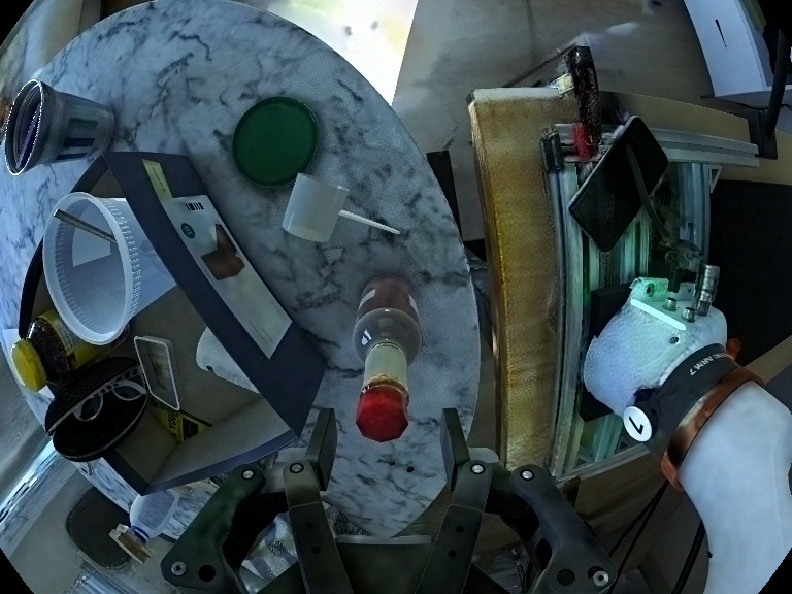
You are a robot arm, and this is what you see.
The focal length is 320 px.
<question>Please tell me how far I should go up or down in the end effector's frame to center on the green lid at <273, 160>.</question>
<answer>14 cm up</answer>
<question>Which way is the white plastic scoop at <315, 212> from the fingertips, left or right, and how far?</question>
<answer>6 cm left</answer>
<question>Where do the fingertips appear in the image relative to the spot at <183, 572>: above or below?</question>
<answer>above</answer>
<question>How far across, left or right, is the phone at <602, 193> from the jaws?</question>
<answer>21 cm right</answer>
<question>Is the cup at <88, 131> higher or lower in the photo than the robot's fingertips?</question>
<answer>higher</answer>
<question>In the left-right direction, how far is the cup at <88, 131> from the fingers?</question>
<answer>32 cm left</answer>
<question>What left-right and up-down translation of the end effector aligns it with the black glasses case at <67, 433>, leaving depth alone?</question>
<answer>39 cm left, then 12 cm down</answer>
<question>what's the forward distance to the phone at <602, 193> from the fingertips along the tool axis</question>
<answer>15 cm</answer>
